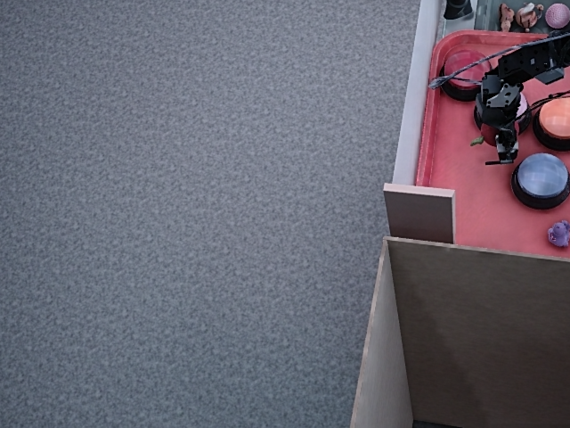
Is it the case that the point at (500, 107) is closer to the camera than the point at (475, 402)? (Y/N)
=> Y
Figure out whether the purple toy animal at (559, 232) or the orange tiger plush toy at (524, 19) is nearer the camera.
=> purple toy animal
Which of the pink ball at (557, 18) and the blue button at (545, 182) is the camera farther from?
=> pink ball
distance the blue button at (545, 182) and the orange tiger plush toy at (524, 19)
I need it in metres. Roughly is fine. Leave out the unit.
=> 0.4
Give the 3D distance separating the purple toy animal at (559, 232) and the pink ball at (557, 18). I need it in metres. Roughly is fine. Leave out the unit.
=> 0.4
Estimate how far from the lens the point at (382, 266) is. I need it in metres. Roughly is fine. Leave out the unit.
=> 1.2
